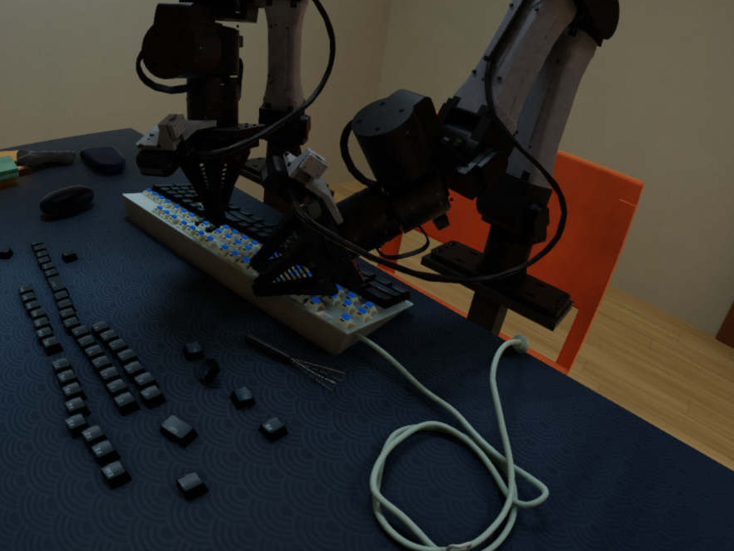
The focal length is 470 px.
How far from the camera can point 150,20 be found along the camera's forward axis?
5.945ft

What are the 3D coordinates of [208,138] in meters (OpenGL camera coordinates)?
(-0.163, 0.140, -0.455)

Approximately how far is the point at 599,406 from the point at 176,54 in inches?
20.77

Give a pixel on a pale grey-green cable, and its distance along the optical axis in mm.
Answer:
(523, 343), 484 mm

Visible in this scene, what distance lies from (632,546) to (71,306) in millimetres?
563

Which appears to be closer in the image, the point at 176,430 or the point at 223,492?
the point at 223,492

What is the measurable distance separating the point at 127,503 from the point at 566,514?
0.322m

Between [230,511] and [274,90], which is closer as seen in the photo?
[230,511]

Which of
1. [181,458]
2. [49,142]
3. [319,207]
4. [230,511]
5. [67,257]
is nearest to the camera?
[230,511]

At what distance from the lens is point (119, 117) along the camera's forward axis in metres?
1.930

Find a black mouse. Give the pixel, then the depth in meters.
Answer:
(77, 199), 0.619 meters

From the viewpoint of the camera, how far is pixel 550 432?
399 mm

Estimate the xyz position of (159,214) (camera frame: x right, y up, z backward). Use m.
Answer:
(-0.277, 0.080, -0.588)

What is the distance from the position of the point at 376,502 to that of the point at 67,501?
0.713 ft

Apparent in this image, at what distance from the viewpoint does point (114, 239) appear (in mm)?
579

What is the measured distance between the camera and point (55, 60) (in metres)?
1.560

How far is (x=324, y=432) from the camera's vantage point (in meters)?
0.367

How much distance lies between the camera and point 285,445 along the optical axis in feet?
1.142

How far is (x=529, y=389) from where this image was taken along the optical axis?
0.450 metres
